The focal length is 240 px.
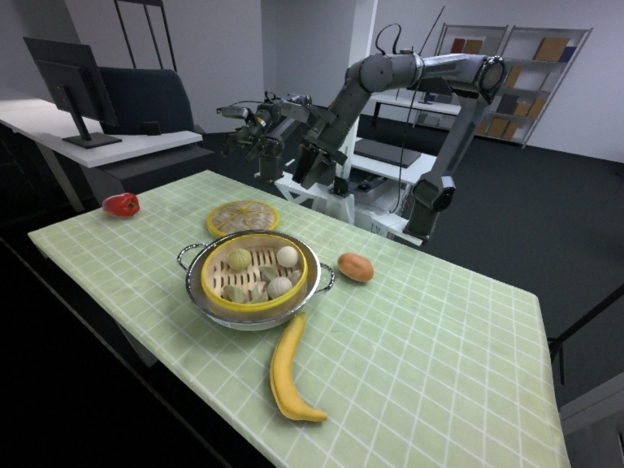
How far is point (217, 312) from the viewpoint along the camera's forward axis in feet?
1.56

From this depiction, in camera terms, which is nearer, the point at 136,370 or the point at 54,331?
the point at 136,370

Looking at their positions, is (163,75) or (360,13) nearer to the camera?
(360,13)

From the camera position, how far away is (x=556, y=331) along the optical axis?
1.41 metres

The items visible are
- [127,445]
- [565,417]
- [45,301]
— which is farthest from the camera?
[45,301]

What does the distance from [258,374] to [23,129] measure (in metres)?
1.90

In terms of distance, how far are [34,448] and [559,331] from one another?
2.47m

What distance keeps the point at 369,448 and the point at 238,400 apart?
208 millimetres

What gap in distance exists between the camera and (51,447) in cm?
85.9

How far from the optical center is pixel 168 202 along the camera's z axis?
84.2cm

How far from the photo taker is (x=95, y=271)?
22.67 inches

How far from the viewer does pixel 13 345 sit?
112.1 cm

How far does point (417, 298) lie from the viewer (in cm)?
58.5

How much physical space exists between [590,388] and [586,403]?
0.85 meters

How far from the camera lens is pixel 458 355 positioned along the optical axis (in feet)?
1.57

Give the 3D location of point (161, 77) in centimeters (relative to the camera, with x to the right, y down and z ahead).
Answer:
(-79.9, -82.9, 129.7)

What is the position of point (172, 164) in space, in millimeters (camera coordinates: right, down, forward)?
(-736, -367, 1293)
